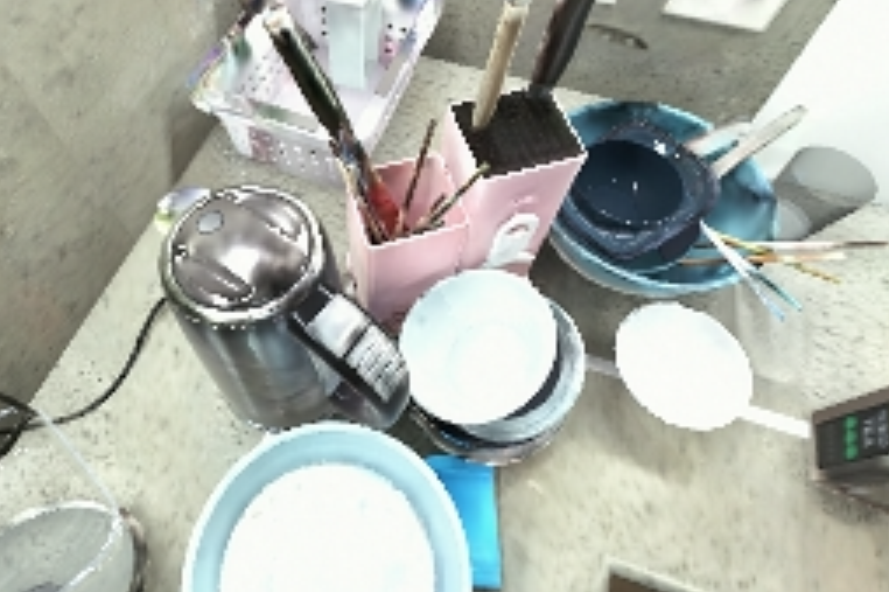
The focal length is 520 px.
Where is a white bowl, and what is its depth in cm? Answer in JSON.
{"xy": [488, 338], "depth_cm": 52.8}
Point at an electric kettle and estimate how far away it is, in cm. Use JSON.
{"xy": [246, 313], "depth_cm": 35.0}
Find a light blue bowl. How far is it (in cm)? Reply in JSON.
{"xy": [215, 527], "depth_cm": 43.1}
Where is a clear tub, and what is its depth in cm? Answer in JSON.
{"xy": [15, 520], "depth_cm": 47.3}
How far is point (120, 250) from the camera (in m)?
0.632
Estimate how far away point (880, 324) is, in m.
0.607
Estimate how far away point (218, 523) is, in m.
0.435
